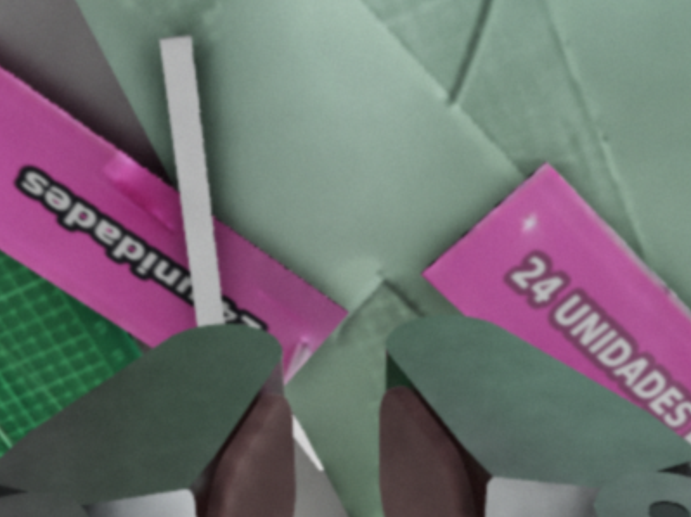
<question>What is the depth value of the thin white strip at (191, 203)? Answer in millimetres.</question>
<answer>277 mm</answer>
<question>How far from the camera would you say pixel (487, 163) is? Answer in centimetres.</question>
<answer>28 cm</answer>
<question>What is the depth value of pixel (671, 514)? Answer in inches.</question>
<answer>5 in</answer>
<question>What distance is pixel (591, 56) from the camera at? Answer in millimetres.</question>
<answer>271 mm</answer>
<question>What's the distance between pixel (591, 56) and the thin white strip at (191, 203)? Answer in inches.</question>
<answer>4 in</answer>
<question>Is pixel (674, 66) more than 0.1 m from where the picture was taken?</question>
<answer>yep</answer>
